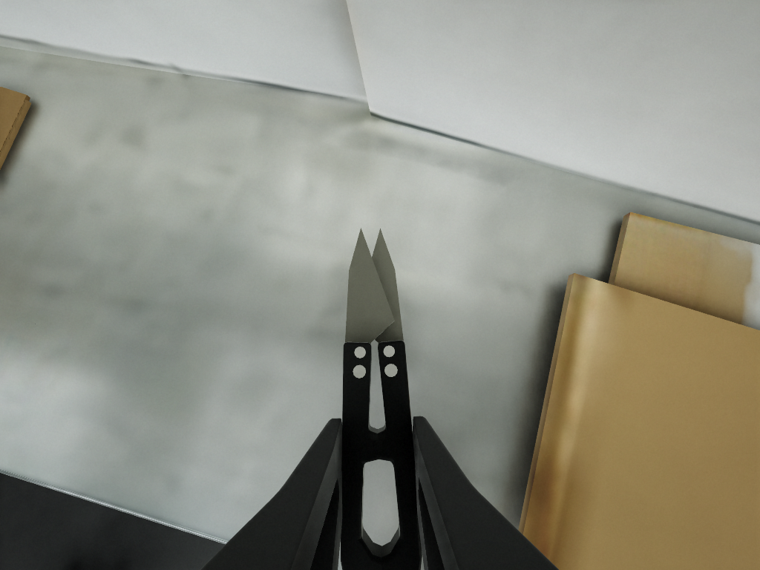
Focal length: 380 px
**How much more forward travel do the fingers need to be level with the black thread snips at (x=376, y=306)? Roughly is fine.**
About 2 centimeters, forward only.

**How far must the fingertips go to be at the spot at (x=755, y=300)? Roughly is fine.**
I estimate 18 centimeters.

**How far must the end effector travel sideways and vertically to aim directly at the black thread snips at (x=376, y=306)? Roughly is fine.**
Move 0 centimeters left and 3 centimeters up to align with the black thread snips at (x=376, y=306).

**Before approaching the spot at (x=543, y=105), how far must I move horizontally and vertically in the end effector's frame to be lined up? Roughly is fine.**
In gripper coordinates, pointing the fingers straight at the spot at (x=543, y=105) calls for a shift of 6 centimeters right and 8 centimeters up.

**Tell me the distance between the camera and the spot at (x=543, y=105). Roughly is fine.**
14 centimeters or so.

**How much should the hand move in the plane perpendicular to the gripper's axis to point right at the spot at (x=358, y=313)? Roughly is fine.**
Approximately 1 centimeter left and 3 centimeters up.

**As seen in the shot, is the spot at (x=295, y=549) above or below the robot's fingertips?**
In the shot, the spot at (x=295, y=549) is below the robot's fingertips.

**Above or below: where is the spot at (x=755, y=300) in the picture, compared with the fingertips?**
In the picture, the spot at (x=755, y=300) is above the fingertips.

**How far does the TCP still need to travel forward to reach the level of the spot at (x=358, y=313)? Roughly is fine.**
2 centimeters more.

